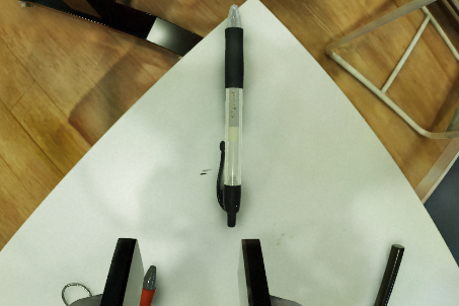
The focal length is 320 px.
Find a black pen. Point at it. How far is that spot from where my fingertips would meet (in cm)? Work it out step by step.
Where the fingertips would meet: pixel (189, 254), depth ≈ 11.7 cm
Black pen: pixel (235, 43), depth ≈ 18.9 cm
Forward = object depth - fingertip depth = 18.9 - 11.7 = 7.2 cm
Right of the fingertips ≈ 2.5 cm
Down from the fingertips ≈ -10.5 cm
Straight-line distance = √(forward² + right² + down²) = √(7.2² + 2.5² + (-10.5)²) = 13.0 cm
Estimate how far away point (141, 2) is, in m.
0.904
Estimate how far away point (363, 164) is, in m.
0.209
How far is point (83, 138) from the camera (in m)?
0.930
